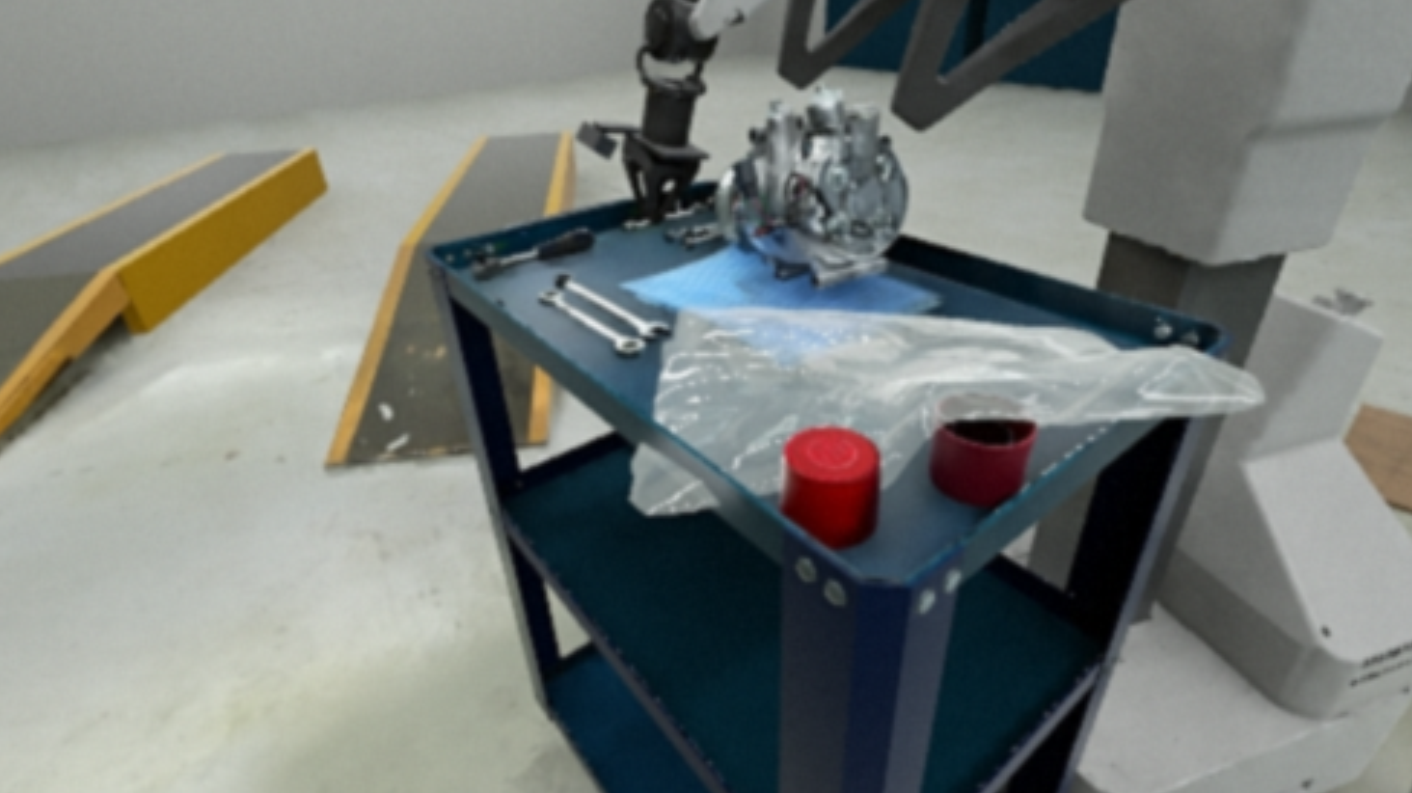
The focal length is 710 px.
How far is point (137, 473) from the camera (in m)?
1.798
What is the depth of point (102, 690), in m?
1.232
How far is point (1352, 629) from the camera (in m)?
0.795
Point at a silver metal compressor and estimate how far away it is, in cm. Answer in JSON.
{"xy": [831, 192], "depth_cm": 58.7}
